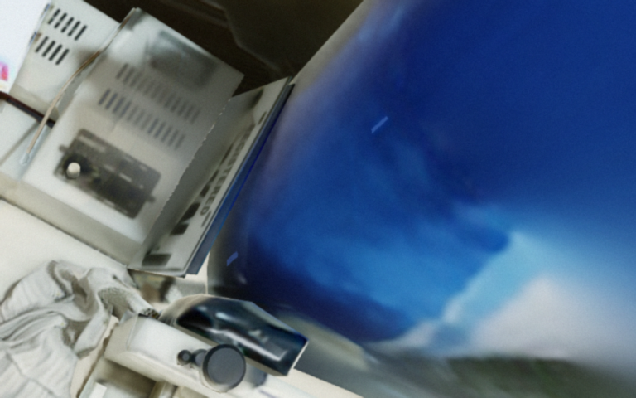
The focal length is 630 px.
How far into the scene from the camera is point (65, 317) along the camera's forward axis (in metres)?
0.59

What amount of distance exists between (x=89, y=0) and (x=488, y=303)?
824 mm

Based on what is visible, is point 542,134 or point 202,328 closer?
point 542,134

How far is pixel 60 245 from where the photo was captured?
0.63 m

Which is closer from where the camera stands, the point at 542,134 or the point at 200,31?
the point at 542,134

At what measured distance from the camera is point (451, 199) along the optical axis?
425mm

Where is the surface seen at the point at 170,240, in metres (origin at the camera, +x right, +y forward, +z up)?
(-0.142, 0.604, -0.040)

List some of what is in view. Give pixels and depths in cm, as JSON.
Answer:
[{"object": "light grey vented machine", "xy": [109, 144], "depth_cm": 57.3}]

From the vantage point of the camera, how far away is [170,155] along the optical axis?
0.59 metres

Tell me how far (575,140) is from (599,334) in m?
0.20

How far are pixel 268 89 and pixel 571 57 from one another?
381 millimetres

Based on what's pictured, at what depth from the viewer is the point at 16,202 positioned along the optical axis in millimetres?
610

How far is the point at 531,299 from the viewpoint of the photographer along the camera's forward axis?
0.47 m

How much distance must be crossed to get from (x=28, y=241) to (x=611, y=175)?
52.3 centimetres

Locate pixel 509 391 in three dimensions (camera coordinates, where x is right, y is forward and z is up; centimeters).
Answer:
(18.2, 59.6, -18.3)

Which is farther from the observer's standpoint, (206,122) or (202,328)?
(206,122)

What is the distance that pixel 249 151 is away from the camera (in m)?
0.59

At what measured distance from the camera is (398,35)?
40.8 cm
